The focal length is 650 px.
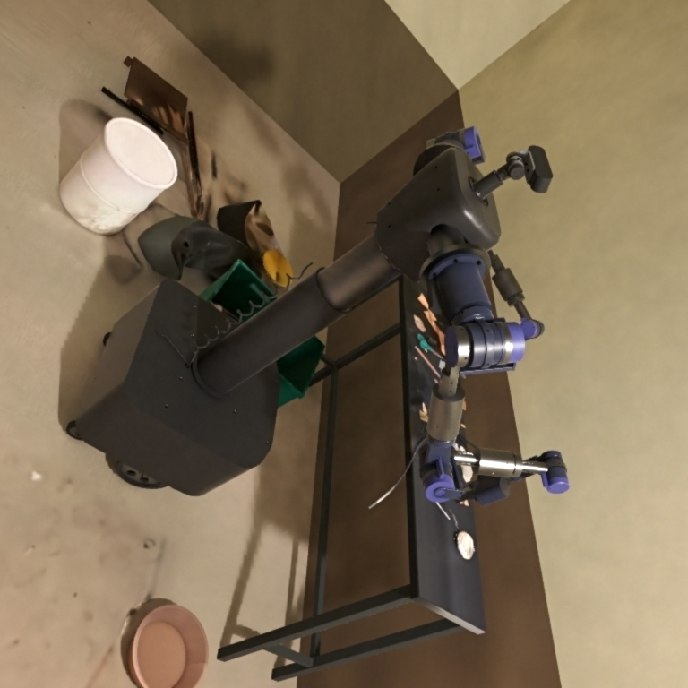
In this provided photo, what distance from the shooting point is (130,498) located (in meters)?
2.251

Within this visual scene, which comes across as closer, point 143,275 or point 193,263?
point 143,275

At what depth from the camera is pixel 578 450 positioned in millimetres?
2106

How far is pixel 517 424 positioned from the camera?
7.688ft

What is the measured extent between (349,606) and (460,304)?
3.248 ft

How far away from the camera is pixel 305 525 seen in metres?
2.832

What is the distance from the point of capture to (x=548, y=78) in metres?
3.492

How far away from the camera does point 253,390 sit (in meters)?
2.367

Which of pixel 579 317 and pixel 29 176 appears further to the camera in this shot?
pixel 29 176

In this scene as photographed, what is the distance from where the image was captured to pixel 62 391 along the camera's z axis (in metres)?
2.248

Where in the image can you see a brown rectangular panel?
(178,136)

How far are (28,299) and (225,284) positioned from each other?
33.35 inches

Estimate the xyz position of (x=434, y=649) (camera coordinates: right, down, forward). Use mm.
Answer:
(286, 972, 2079)

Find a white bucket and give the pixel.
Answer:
[119,174]

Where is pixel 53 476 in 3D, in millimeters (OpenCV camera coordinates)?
(-925, 420, 2081)

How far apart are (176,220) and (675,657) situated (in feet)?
7.991

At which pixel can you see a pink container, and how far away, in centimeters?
[162,649], 208.0 centimeters

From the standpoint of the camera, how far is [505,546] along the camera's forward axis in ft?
6.889

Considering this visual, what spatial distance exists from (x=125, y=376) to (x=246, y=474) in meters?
0.903

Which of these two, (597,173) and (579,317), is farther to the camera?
(597,173)
